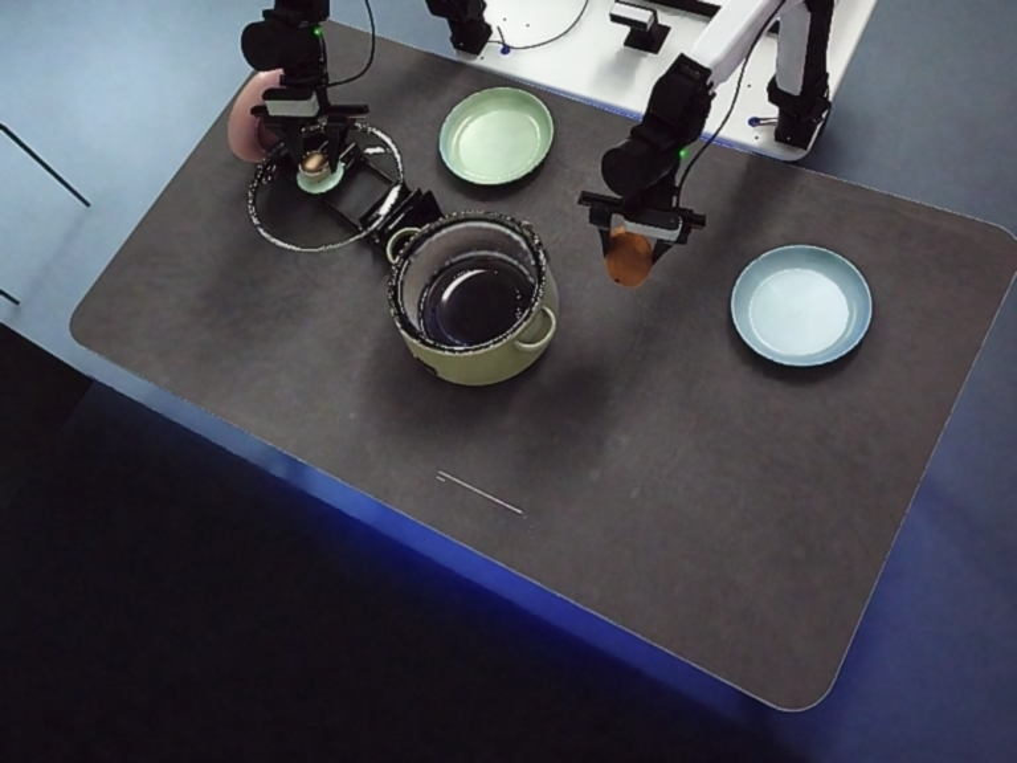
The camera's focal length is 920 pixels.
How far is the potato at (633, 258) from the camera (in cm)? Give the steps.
Real span ≈ 6.3 cm
Edge pixels: (608, 252), (652, 264)
Span in pixels = sqrt((652 - 608)^2 + (264 - 252)^2) = 46 px
Depth = focal length * real span / span in pixels = 920 * 6.3 / 46 = 126.0 cm
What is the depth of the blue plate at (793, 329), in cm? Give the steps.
Real span ≈ 19.9 cm
Edge pixels: (730, 305), (871, 305)
Span in pixels = 871 - 730 = 141 px
Depth = focal length * real span / span in pixels = 920 * 19.9 / 141 = 129.8 cm
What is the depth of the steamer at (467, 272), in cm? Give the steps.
Real span ≈ 26.6 cm
Edge pixels: (455, 213), (491, 383)
Span in pixels = sqrt((491 - 455)^2 + (383 - 213)^2) = 174 px
Depth = focal length * real span / span in pixels = 920 * 26.6 / 174 = 140.6 cm
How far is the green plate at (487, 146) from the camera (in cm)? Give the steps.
Real span ≈ 19.6 cm
Edge pixels: (439, 136), (552, 136)
Span in pixels = 552 - 439 = 113 px
Depth = focal length * real span / span in pixels = 920 * 19.6 / 113 = 159.6 cm
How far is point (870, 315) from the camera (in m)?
1.319
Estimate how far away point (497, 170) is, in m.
1.563
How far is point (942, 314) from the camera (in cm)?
133.0
